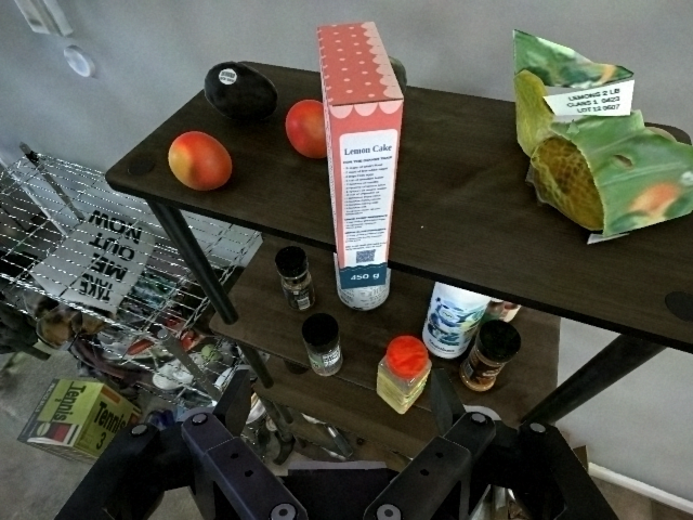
width of the dark avocado at 239,80 in scene: 8.6 cm
estimated 3D distance, the dark avocado at 239,80 to the yellow-green cardboard box at 53,429: 149.9 cm
farther from viewpoint the dark avocado at 239,80 vs the yellow-green cardboard box at 53,429: the yellow-green cardboard box
